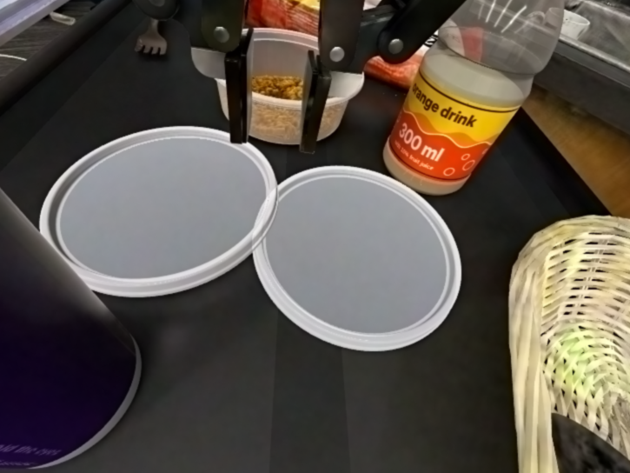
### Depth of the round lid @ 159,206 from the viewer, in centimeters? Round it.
16 cm

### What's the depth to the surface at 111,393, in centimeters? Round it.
10 cm

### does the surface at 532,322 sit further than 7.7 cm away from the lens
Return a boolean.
true

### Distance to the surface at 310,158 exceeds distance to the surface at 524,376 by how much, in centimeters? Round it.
13 cm

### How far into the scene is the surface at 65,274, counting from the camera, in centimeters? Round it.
7 cm

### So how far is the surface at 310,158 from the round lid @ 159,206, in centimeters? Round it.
11 cm

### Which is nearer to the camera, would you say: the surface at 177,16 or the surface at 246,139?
the surface at 177,16

